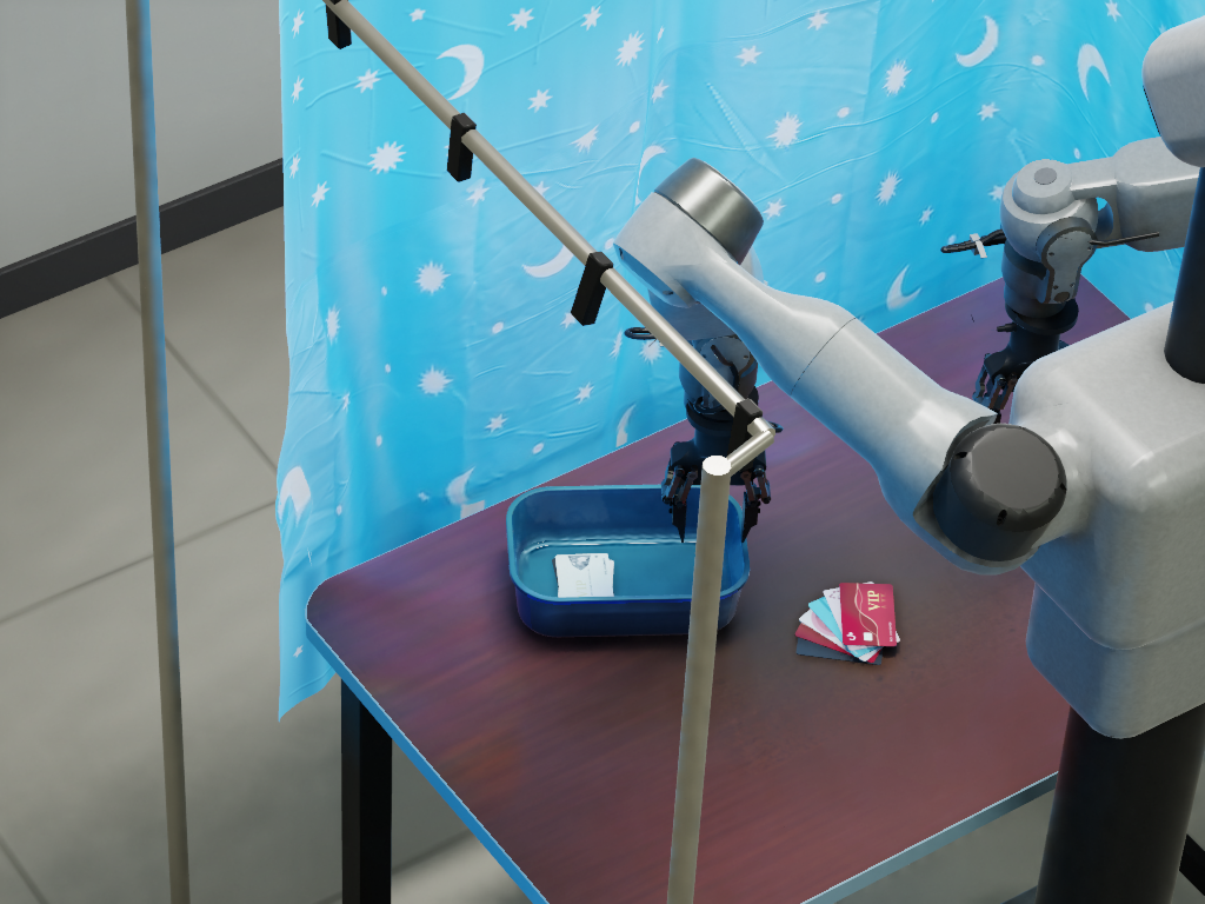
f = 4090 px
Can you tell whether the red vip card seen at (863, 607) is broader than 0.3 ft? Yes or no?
No

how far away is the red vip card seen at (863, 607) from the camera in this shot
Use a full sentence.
The camera is separated from the red vip card seen at (863, 607) by 13.5 ft.

